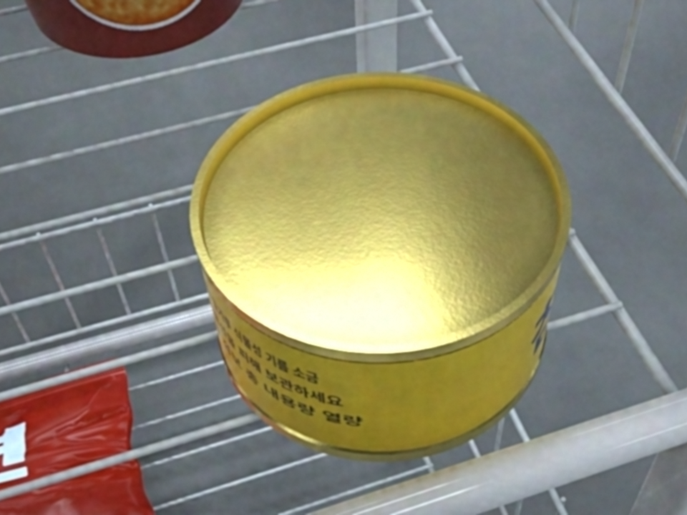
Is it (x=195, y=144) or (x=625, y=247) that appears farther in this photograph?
(x=195, y=144)

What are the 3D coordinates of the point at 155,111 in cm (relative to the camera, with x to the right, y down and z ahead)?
(-14.6, -11.3, 74.3)

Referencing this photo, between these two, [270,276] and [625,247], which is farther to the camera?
[625,247]

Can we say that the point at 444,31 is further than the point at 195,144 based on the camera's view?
Yes

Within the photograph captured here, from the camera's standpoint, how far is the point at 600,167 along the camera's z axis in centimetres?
69.1

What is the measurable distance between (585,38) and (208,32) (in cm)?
56.5

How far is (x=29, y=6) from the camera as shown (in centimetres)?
28.0

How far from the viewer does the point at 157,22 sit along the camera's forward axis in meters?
0.27

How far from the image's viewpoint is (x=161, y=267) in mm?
230

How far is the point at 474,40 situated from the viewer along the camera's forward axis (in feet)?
2.58

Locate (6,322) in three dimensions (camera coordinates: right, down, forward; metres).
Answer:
(-0.218, 0.042, 0.621)

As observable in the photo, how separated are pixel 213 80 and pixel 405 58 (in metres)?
0.16

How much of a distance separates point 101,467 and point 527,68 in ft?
2.06

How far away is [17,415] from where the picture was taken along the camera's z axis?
0.47m

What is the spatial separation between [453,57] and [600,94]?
0.50 meters

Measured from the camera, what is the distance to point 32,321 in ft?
2.04

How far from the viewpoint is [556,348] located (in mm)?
594

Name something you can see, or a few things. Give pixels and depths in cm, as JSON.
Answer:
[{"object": "yellow tin", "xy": [329, 283], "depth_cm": 17.7}]
